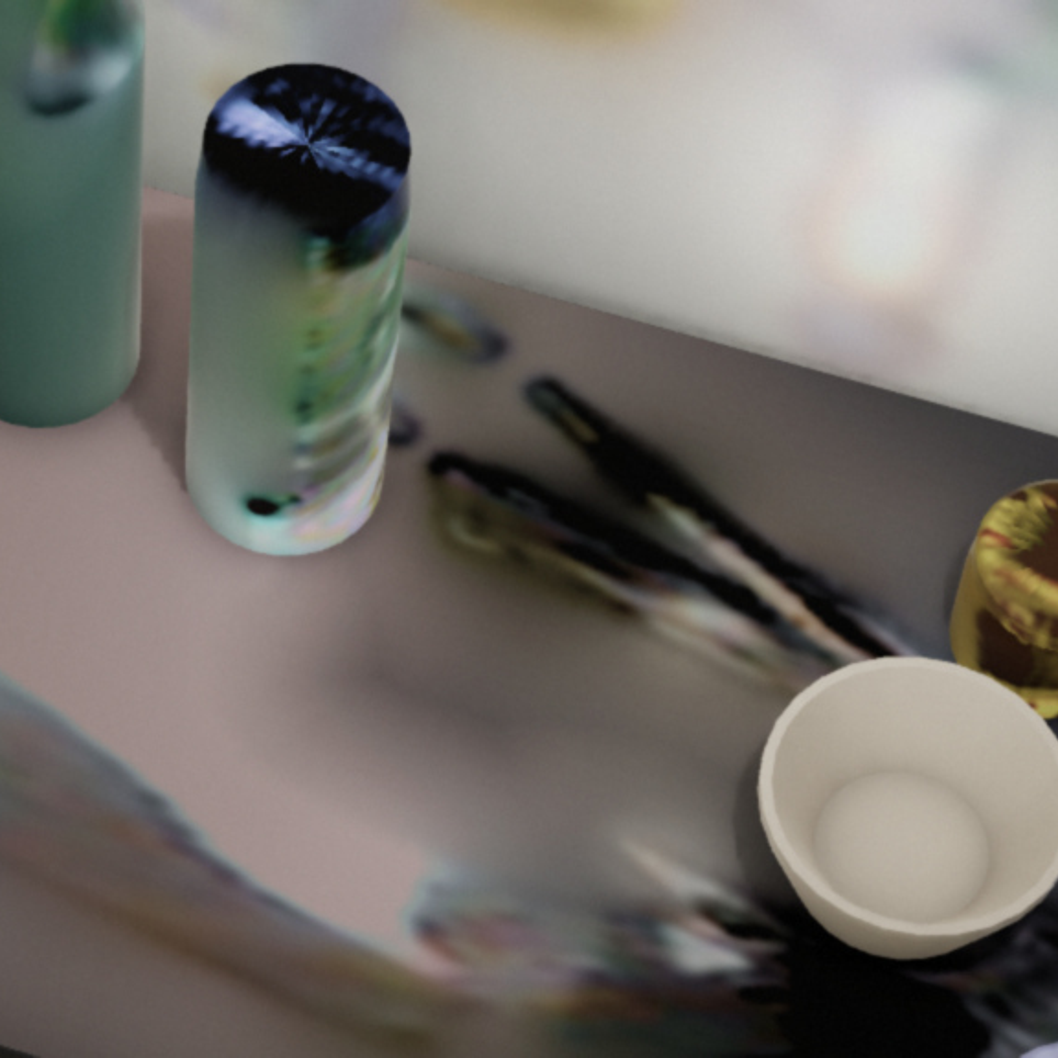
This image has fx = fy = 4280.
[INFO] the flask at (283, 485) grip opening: 0.07 m.
